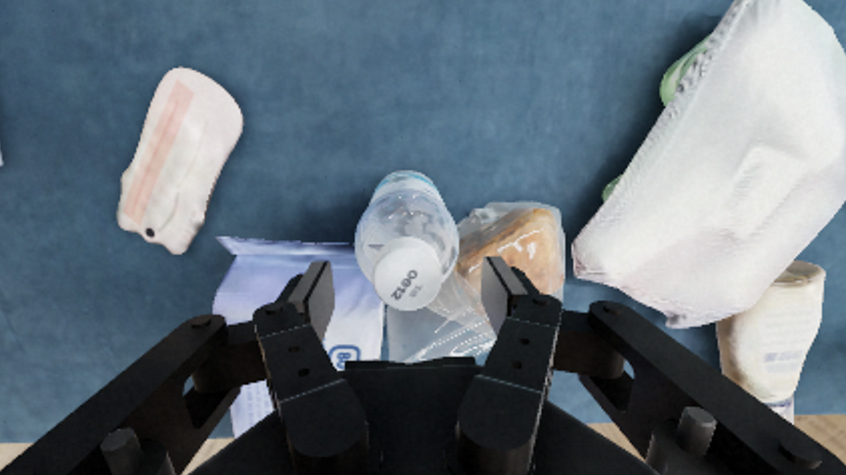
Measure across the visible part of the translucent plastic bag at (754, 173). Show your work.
Real size ~ 14.6 cm
Opposite edges: (663, 112), (827, 221)
Size in pixels = sqrt((827 - 663)**2 + (221 - 112)**2) = 197 px
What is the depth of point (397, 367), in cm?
8.5
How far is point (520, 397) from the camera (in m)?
0.06
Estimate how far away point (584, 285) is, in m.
0.34
